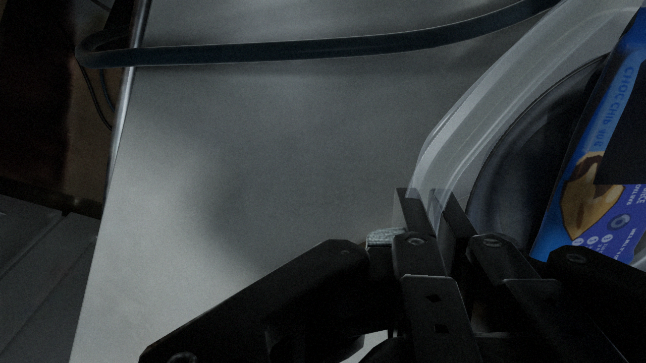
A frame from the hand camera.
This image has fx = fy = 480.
Q1. The point at x=545, y=168 closer than 0.1 m to the lens? Reply YES or NO.
A1. NO

Q2. Can you estimate how far the point at x=136, y=58 is from the point at x=78, y=301? Report lengths in meters.
A2. Approximately 0.748 m.

Q3. please estimate depth for the point at x=352, y=190
Report lengths in meters.
A3. Roughly 0.262 m from the viewpoint.

Q4. Using depth, how far is the point at x=545, y=168 from the point at x=76, y=28? Report lengths in meters.
A4. I get 1.134 m.

Q5. How long would a straight line from the point at x=352, y=190 to the point at x=35, y=179 be? Report lengths in meters.
A5. About 1.176 m apart.

